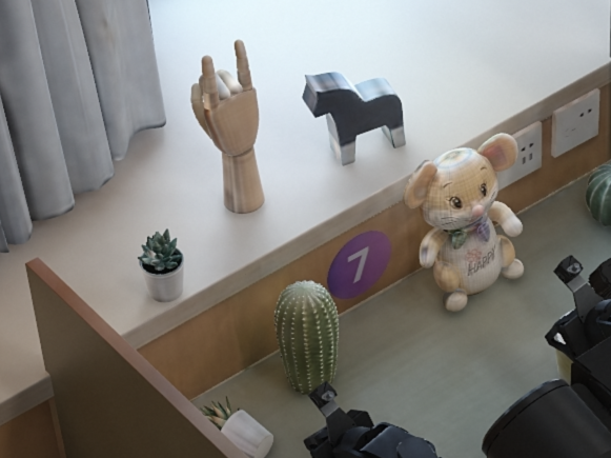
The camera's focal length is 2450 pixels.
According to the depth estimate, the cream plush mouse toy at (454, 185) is 3.5m from the camera.
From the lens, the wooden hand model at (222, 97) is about 3.4m away.
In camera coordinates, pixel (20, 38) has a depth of 3.3m.
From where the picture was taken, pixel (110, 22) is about 3.5m away.
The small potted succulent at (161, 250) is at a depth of 3.4m.
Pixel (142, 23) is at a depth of 3.5m.
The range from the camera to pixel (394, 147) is 3.6m.
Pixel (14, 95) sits 3.4m from the camera.
